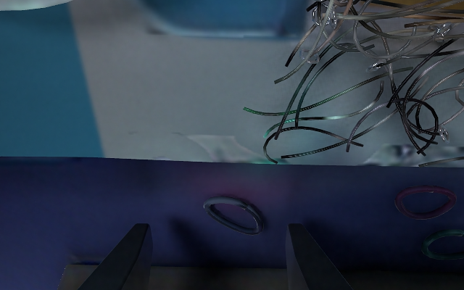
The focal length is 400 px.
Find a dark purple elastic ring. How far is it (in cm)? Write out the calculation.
Location: (423, 189)
Edge pixels: (394, 202), (456, 202)
Apparent size = 456 − 394 = 62 px
True size ≈ 1.8 cm
Depth = focal length × true size ÷ apparent size = 400 × 1.8 ÷ 62 = 11.6 cm
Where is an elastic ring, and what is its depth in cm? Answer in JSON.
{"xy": [207, 209], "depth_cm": 12.4}
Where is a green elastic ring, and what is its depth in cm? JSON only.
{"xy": [434, 234], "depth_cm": 13.1}
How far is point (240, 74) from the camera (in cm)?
9.4
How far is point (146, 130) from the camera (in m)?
0.105
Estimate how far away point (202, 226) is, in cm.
13.3
